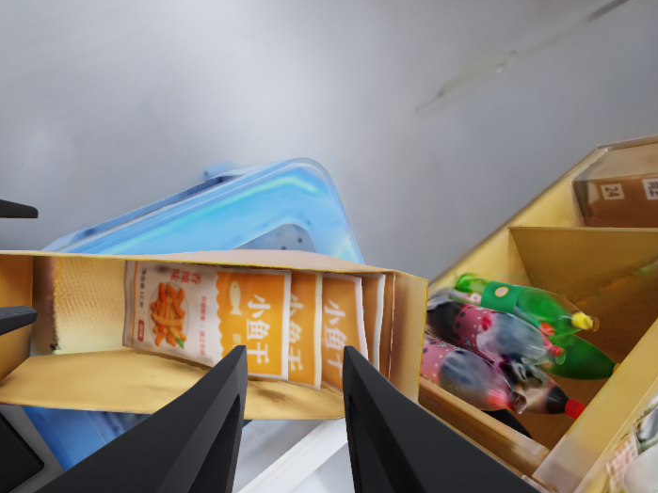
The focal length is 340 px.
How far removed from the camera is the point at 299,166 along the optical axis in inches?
10.98

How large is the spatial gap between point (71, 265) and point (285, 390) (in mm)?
157

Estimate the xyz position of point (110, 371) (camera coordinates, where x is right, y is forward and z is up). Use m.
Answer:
(-0.127, 0.188, -0.072)

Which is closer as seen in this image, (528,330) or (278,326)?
(278,326)

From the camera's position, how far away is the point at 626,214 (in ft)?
3.640

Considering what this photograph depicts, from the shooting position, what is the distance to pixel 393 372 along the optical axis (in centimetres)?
18.1

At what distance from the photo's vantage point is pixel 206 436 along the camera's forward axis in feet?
0.219

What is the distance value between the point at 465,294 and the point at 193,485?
900 millimetres

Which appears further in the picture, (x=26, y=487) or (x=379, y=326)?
(x=26, y=487)

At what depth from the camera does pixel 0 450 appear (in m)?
0.380

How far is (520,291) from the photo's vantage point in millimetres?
804

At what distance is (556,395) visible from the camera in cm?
65.7

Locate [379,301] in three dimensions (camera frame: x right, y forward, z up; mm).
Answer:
(24, 177, -28)

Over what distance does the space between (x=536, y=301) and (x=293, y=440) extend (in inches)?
27.90

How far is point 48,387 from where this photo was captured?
0.165m

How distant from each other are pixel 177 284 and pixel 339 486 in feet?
0.766
